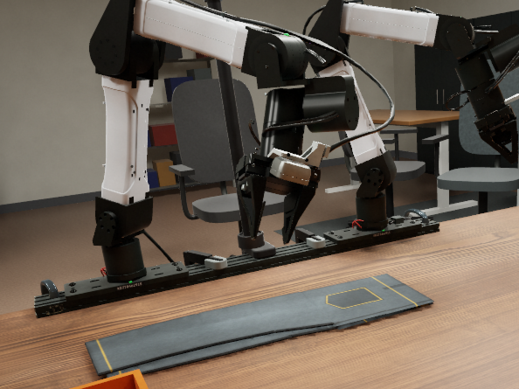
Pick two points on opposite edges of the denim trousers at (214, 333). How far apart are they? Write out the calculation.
True size ≈ 47.1 cm
Edges: (91, 362), (412, 288)
Size in pixels = √((412 - 91)² + (362 - 288)²) = 329 px
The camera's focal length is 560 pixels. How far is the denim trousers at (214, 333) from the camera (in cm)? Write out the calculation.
Depth = focal length × true size / size in pixels = 560 × 47.1 / 329 = 80.2 cm
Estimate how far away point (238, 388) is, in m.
0.654
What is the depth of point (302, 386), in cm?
64.7
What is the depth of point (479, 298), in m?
0.858
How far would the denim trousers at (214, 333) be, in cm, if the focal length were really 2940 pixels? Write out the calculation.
Depth = focal length × true size / size in pixels = 2940 × 47.1 / 329 = 420.9 cm
